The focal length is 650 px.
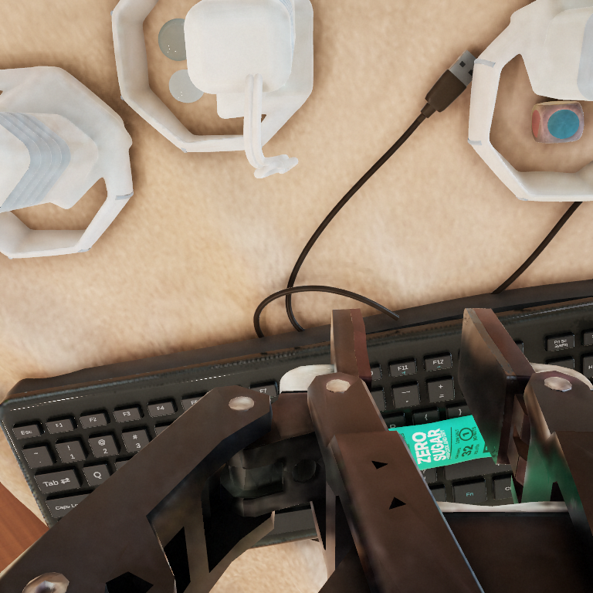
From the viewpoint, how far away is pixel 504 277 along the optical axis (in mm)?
361

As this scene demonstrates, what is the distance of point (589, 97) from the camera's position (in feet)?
0.831

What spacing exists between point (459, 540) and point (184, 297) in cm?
29.3

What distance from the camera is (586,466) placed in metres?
0.094

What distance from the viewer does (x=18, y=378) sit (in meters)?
0.379

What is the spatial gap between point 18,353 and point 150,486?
0.296m

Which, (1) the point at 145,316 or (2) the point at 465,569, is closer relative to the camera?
(2) the point at 465,569

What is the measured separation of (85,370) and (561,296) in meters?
0.265

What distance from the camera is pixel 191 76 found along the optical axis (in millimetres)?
216

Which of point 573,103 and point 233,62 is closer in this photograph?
point 233,62

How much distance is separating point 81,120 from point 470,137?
0.608ft

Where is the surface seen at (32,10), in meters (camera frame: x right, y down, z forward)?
(-0.127, -0.138, 0.314)

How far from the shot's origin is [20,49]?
0.322 metres

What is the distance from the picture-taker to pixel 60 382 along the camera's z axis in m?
0.360

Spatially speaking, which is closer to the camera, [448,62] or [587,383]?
[587,383]

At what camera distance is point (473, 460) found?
37.8cm

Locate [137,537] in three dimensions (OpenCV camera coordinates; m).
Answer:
(-0.021, 0.032, 0.087)
